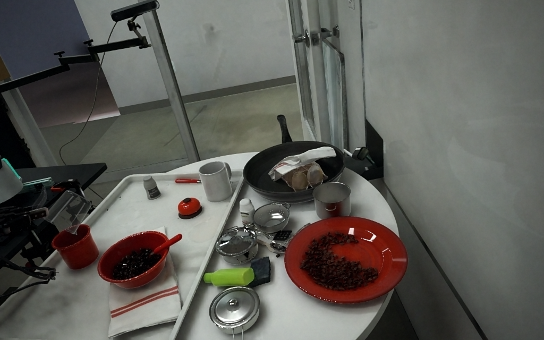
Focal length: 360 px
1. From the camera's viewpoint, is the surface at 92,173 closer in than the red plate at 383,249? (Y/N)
N.
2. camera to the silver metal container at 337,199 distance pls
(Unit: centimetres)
Roughly 97.7 cm.
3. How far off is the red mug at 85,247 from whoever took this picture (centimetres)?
Roughly 90.1 cm.
